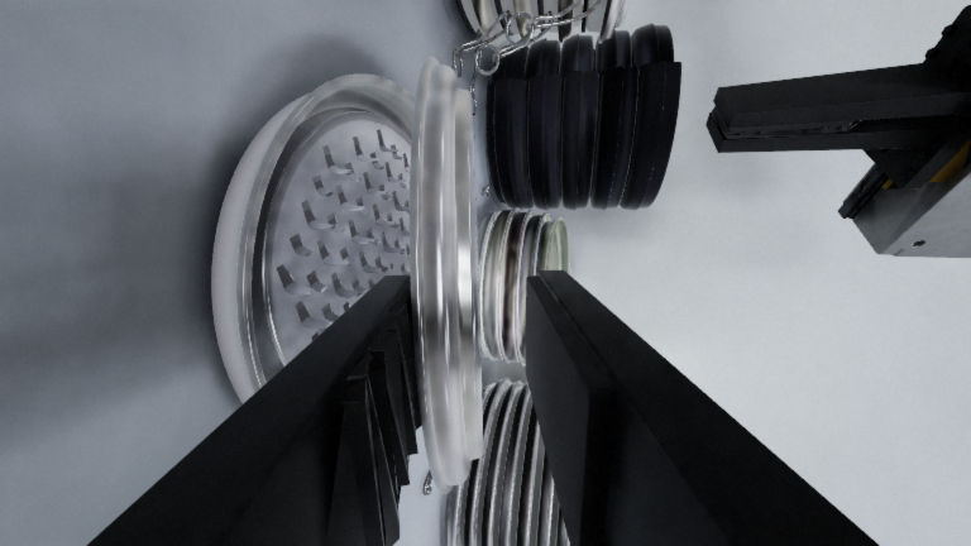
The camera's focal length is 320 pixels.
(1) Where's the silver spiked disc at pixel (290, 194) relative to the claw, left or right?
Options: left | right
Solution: left
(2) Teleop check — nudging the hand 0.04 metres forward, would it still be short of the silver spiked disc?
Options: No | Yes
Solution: No
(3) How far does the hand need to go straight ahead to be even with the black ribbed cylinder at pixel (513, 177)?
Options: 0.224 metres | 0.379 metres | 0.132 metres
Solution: 0.224 metres
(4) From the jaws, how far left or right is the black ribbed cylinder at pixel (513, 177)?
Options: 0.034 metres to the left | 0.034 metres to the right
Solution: 0.034 metres to the right
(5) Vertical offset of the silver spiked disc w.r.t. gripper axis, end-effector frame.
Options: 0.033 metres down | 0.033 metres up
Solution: 0.033 metres up
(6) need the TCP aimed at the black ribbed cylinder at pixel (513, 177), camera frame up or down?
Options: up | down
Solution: up
